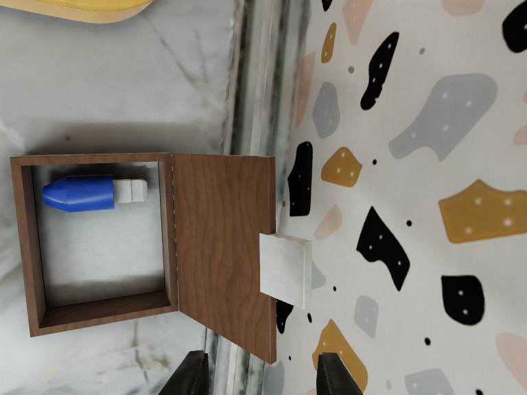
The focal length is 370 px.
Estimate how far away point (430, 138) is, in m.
0.183
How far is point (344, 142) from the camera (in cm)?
24.4
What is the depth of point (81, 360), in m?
0.219
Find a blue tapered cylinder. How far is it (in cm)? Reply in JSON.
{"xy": [75, 200], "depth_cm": 18.6}
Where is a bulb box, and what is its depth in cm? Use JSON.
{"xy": [93, 254], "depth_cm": 20.9}
